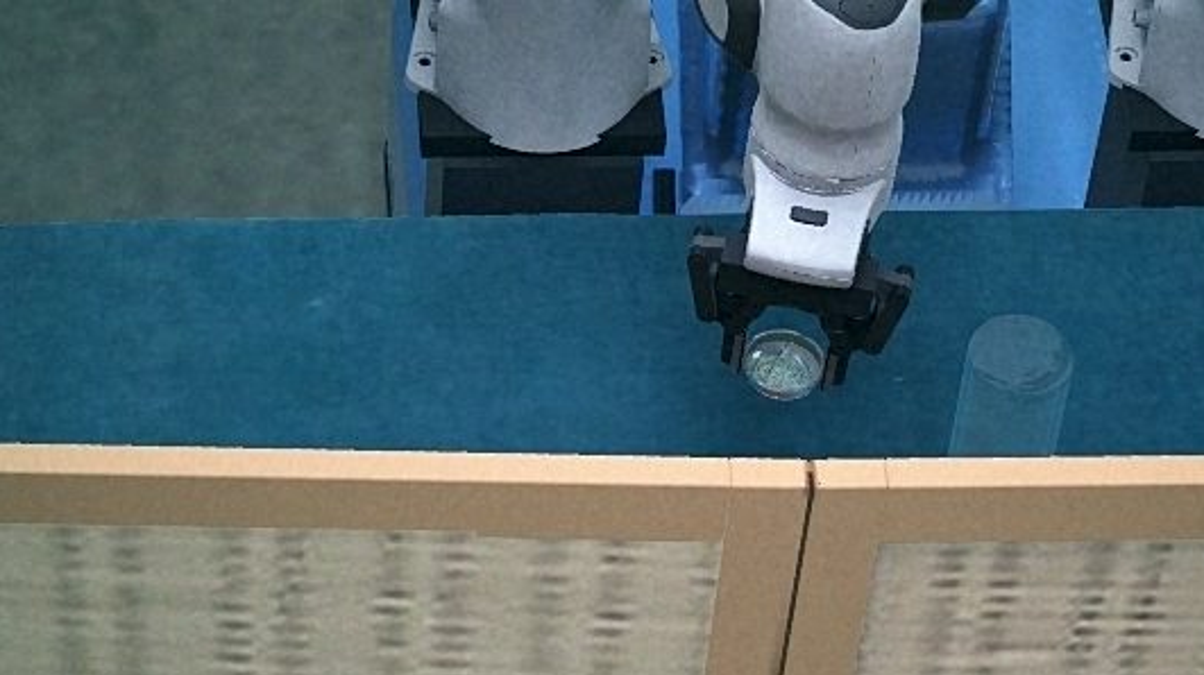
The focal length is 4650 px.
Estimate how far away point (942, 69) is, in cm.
337.6
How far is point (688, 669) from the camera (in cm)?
191.0
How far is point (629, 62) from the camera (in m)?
3.217
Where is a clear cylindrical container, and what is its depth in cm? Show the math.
Location: (994, 411)
Edges: (961, 381), (1065, 400)
Size in the image = √((1065 − 961)² + (400 − 381)²) = 106 px
Real size ≈ 6.6 cm
Distance from the camera = focal length × real size ÷ size in the image = 4650 × 6.6 ÷ 106 = 289.5 cm
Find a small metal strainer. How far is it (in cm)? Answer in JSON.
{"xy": [776, 377], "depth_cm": 285.7}
